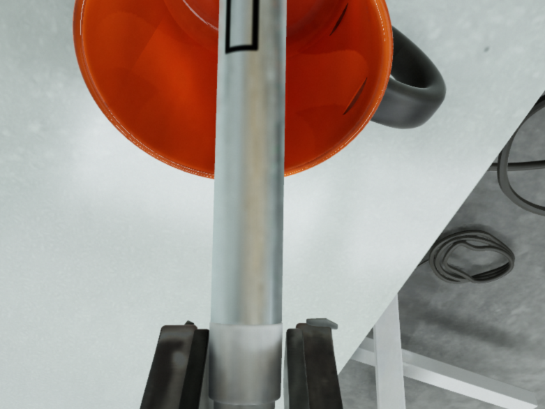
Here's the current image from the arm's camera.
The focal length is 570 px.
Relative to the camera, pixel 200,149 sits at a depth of 8 inches.
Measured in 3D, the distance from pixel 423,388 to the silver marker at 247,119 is 73 inches.
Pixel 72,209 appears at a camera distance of 13 inches.
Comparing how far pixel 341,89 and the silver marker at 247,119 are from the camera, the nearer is the silver marker at 247,119.
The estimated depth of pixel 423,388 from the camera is 70 inches.
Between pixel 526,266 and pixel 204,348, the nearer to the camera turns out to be pixel 204,348.
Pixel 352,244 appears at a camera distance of 13 inches.
